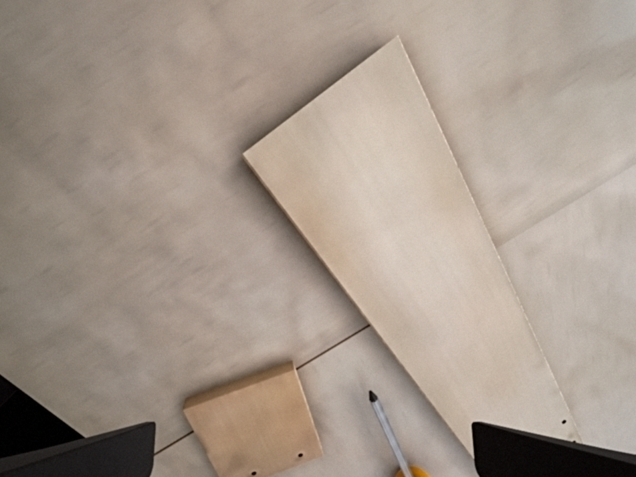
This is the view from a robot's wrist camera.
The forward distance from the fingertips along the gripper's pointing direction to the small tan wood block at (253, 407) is eight centimetres.
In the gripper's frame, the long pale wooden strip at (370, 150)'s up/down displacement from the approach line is eleven centimetres up.
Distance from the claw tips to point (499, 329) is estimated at fifteen centimetres.
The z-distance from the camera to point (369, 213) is thirteen centimetres.
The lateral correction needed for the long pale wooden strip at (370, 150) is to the right.
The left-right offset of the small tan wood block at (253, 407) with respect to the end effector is three centimetres left.
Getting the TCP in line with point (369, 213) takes three centimetres right and eight centimetres up.
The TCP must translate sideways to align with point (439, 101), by seven centimetres right.
